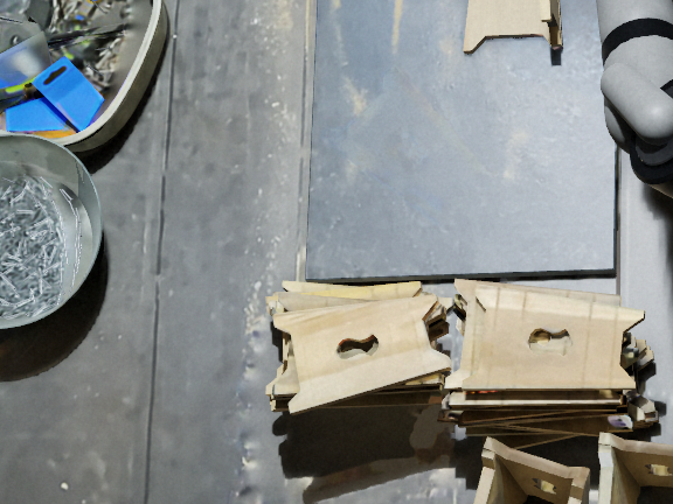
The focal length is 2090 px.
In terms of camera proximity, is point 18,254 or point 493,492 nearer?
point 493,492

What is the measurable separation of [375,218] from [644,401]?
0.337 meters

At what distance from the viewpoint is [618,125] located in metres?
1.558

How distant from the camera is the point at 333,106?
85.61 inches

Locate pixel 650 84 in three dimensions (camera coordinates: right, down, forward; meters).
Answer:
(0.227, -0.121, 1.514)

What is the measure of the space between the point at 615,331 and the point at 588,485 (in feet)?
0.479

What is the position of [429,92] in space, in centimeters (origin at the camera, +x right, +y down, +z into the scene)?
(9.6, -16.4, 215.3)

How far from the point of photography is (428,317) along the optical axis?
1.962 m

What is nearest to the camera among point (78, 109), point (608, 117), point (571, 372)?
point (608, 117)

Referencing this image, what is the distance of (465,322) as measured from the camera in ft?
6.381

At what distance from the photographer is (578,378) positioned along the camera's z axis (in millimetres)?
1896

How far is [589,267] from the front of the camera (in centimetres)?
206.7

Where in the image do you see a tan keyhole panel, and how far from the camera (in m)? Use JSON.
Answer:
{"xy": [610, 322], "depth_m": 1.902}

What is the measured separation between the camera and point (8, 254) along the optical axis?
86.66 inches

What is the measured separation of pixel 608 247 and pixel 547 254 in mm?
61

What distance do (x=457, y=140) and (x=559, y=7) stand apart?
0.560 feet

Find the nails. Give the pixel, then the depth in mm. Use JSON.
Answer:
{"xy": [23, 258], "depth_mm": 2202}

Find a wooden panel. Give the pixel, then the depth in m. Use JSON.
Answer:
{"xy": [569, 415], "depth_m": 1.952}

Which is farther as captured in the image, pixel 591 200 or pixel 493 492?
pixel 591 200

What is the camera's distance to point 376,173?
2145 millimetres
